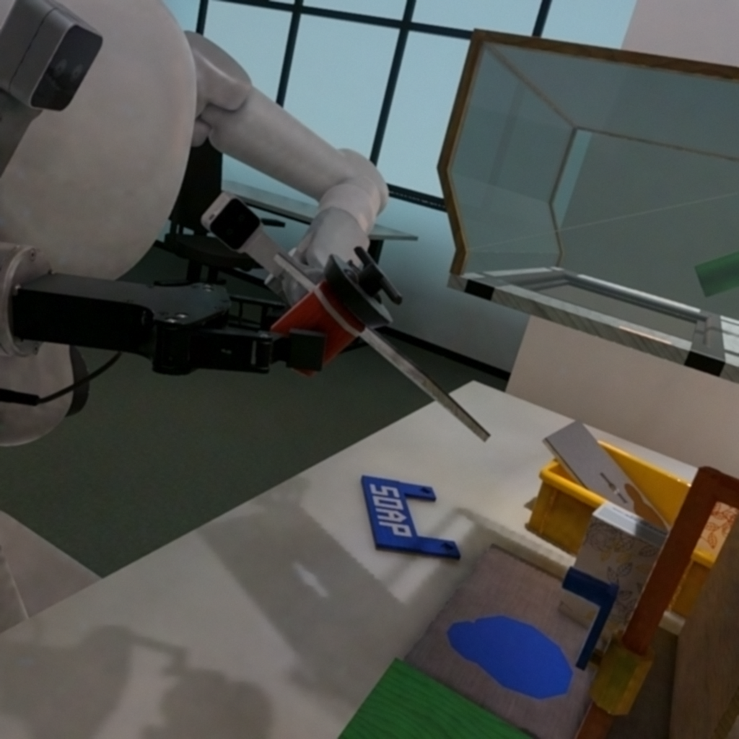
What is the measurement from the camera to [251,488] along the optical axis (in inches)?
80.77

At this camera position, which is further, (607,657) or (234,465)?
(234,465)

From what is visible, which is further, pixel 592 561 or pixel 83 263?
pixel 83 263

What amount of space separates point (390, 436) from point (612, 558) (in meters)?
0.377

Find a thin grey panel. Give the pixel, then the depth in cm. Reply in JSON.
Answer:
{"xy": [385, 346], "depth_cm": 38.6}

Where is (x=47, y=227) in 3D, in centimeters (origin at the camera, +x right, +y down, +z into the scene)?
(-30.4, -13.4, 59.1)

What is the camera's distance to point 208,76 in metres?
0.781

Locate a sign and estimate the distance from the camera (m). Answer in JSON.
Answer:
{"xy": [395, 539], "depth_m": 0.591}

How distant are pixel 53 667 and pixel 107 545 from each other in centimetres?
135.6

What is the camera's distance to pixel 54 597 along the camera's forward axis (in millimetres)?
1029

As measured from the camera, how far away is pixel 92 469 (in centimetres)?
192.6

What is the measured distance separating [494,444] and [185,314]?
26.72 inches

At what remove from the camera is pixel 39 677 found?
37.2cm

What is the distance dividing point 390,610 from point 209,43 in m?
0.740

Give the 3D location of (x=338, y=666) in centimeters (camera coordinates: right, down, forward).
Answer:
(-2.2, 20.7, 43.7)

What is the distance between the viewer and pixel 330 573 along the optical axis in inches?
20.96

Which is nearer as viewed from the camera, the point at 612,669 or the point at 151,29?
the point at 612,669

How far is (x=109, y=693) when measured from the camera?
0.374 metres

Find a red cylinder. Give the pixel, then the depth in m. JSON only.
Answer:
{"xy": [357, 299], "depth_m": 0.302}

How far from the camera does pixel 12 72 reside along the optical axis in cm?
26.6
